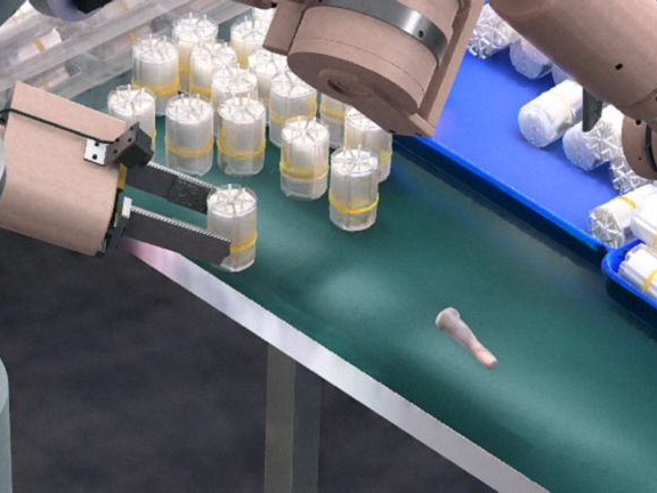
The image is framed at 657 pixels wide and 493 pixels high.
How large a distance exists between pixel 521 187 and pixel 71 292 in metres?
1.171

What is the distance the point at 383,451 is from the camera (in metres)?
3.602

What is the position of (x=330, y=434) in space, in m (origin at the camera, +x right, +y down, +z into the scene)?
(0.002, 0.205, 3.622)

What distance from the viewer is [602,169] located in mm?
2764

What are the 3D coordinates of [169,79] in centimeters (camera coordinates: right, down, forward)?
(-13.4, -14.1, 279.2)

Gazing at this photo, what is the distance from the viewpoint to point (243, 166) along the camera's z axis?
273.6 centimetres

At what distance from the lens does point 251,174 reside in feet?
8.999

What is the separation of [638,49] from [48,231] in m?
0.620

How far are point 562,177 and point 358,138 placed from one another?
6.96 inches

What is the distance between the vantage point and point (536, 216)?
8.797 feet

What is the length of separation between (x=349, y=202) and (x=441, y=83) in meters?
0.680

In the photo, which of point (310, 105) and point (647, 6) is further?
point (310, 105)

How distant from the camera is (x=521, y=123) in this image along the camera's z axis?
2.787 metres

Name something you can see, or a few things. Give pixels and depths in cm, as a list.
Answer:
- blue tray [648, 315]: 258.7 cm

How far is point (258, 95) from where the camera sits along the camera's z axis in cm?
278.7

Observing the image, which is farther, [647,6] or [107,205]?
[107,205]

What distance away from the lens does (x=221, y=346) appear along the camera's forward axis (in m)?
3.741

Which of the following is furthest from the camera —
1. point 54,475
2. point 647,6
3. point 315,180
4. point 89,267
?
point 89,267
